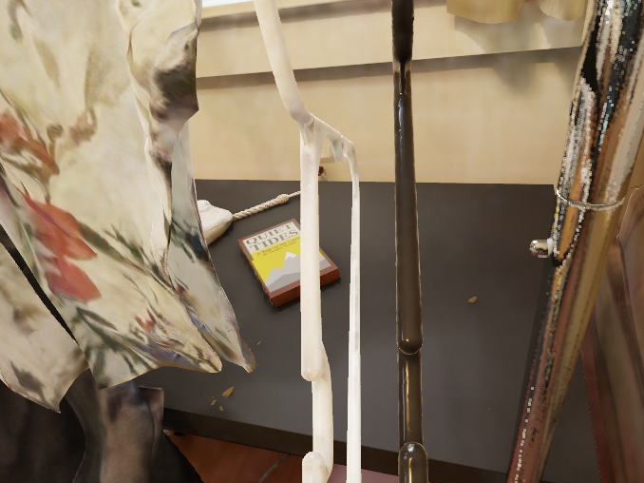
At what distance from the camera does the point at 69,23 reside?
18.2cm

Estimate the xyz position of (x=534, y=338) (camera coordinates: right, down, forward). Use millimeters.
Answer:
(112, 51, 188)

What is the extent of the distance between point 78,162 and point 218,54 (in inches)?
41.37

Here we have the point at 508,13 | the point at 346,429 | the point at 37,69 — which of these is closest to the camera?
the point at 37,69

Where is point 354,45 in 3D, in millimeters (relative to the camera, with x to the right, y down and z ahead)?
(94, -489, 1013)

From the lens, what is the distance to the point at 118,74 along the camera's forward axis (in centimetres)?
19.1

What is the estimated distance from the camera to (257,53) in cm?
112.3

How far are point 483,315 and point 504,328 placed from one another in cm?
3.2

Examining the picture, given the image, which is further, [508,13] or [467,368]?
[508,13]

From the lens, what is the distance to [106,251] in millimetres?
270

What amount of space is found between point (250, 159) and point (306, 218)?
51.06 inches

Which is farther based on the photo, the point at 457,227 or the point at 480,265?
the point at 457,227

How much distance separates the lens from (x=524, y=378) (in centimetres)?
21.1

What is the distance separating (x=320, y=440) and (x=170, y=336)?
214mm

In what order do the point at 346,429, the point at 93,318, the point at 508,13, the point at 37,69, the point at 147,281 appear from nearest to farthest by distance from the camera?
the point at 37,69 < the point at 147,281 < the point at 93,318 < the point at 346,429 < the point at 508,13

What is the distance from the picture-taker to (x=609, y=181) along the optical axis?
4.97 inches

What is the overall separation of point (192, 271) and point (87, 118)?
132mm

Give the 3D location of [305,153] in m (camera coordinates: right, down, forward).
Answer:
(-0.005, -0.035, 0.166)

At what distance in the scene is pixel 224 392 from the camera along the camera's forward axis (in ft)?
1.53

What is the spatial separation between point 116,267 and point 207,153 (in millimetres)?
1235

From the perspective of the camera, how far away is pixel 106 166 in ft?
0.73

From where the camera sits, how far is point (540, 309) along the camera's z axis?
176 mm

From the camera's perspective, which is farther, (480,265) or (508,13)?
(508,13)
